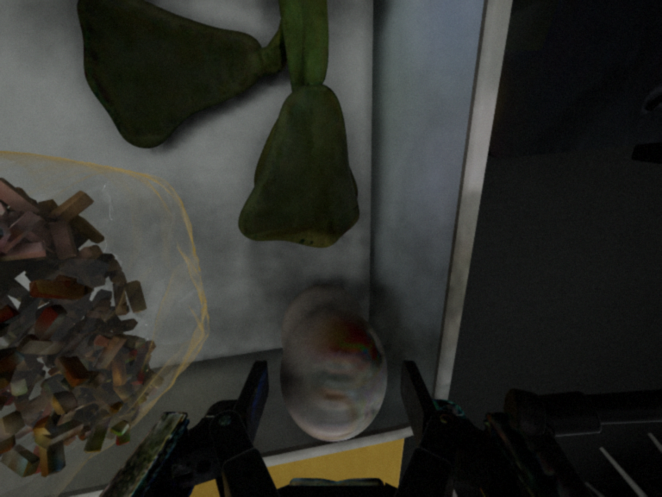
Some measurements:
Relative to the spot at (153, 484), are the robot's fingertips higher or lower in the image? higher
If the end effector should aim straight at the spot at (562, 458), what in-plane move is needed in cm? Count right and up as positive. (18.6, -11.9)
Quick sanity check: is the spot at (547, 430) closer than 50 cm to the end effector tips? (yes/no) yes
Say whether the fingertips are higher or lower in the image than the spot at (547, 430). higher
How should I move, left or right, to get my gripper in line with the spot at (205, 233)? left
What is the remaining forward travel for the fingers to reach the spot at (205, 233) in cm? 3.9
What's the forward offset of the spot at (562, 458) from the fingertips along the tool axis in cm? 4.4
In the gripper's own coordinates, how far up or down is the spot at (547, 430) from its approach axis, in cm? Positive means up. -11.5
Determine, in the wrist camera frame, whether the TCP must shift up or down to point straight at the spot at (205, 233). up
